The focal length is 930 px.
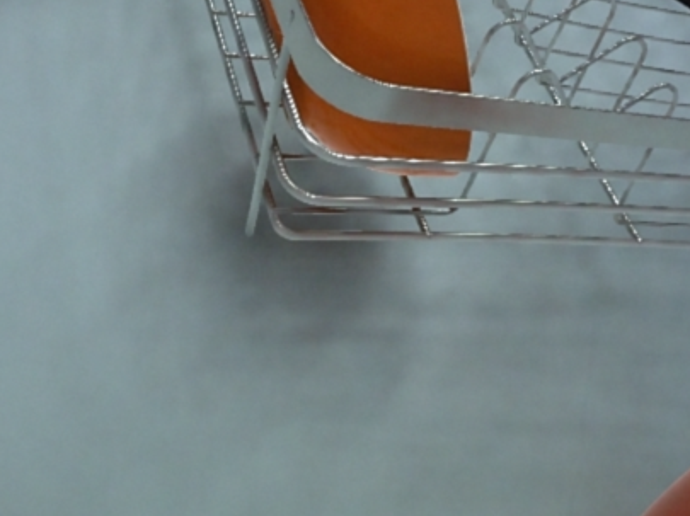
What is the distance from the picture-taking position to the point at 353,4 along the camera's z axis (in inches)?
11.73

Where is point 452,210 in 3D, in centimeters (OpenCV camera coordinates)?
(4.3, -1.9, 37.4)

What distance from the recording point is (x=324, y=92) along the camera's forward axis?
0.28m

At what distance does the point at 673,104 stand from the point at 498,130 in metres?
0.12

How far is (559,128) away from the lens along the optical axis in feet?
1.00

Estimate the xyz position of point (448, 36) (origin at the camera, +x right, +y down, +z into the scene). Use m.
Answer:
(0.033, -0.070, 0.294)

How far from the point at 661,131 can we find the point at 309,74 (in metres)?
0.13

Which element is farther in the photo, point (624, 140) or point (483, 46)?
point (483, 46)

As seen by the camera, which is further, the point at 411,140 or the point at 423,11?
the point at 411,140

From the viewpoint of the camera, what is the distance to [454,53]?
0.30 m

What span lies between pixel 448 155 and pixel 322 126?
4.6cm

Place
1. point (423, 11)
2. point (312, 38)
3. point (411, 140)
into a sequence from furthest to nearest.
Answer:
1. point (411, 140)
2. point (423, 11)
3. point (312, 38)

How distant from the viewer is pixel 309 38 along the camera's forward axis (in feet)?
0.90

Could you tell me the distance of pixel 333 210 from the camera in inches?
13.83

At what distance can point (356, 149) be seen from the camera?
0.33 meters

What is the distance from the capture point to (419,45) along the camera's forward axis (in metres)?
0.30

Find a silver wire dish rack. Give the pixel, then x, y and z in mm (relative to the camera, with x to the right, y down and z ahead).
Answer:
(300, 40), at (-13, -66, 278)

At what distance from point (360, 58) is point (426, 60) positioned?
0.02m
